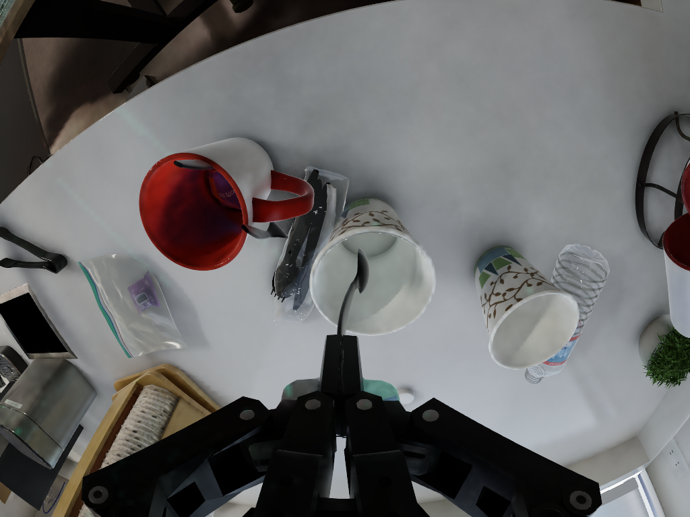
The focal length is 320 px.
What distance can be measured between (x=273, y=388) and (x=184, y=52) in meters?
1.190

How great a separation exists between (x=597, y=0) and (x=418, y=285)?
355 millimetres

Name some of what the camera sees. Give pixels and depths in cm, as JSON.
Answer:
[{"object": "white mug", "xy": [194, 215], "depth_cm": 26.5}, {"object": "black spoon", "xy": [362, 269], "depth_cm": 21.0}, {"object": "mug rack", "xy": [640, 199], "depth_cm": 26.7}, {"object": "metallic container", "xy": [37, 406], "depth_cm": 37.1}, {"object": "small potted plant", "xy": [660, 338], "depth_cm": 32.3}, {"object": "clear zip bag", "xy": [133, 326], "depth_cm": 38.6}]

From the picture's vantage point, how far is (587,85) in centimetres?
22.9

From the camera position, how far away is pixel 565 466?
618 millimetres

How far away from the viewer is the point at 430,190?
0.978 feet

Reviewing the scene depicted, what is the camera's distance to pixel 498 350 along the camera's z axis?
0.267m

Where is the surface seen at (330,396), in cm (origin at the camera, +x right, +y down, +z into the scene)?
(-0.4, 4.3, 9.4)

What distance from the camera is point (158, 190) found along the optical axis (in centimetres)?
21.7

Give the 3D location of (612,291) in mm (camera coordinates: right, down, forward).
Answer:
(376, 46, 342)

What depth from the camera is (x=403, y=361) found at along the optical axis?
1.338ft

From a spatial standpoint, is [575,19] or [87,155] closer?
[575,19]

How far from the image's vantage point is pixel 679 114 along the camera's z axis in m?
0.207

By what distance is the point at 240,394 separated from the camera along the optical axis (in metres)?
0.465

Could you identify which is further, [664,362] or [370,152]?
[664,362]

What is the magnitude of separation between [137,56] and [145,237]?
0.901 meters

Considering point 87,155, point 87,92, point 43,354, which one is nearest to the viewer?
point 87,155

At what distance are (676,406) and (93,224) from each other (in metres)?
1.223
